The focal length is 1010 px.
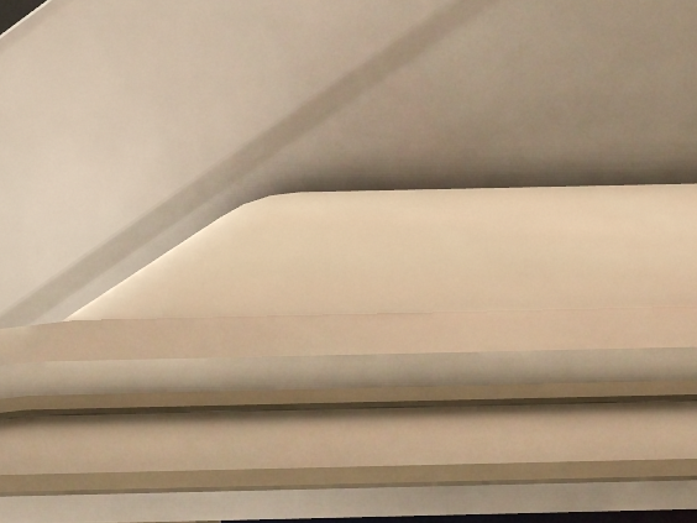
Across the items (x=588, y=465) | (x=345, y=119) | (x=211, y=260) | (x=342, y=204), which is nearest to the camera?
(x=588, y=465)

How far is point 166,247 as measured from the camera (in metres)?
0.18

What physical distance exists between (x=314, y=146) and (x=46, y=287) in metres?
0.05

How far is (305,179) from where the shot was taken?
177mm

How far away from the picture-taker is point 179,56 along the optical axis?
0.17 meters

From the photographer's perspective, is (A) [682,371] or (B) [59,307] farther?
(B) [59,307]

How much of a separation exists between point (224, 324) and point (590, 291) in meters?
0.04

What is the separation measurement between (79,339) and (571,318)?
0.101 feet

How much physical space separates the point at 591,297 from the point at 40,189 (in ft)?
0.39

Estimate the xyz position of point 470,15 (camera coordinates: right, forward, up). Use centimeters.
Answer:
(2.0, 16.6, 4.1)

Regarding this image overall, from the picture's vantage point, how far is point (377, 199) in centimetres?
15.7

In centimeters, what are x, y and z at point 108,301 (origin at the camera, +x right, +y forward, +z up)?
(-2.4, 10.5, -0.4)

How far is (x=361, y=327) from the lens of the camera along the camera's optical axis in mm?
65

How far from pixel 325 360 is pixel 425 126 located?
0.384 feet

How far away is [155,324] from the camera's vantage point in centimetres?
6.7

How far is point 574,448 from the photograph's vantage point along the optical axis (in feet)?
0.18

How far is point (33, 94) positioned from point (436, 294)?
0.347ft

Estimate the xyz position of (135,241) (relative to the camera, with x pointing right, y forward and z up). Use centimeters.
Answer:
(-3.7, 18.3, 0.4)

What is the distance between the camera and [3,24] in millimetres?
957

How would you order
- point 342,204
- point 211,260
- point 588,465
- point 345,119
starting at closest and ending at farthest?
1. point 588,465
2. point 211,260
3. point 342,204
4. point 345,119

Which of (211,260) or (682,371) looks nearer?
(682,371)

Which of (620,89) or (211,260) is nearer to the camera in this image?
(211,260)

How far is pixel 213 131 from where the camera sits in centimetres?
17.4
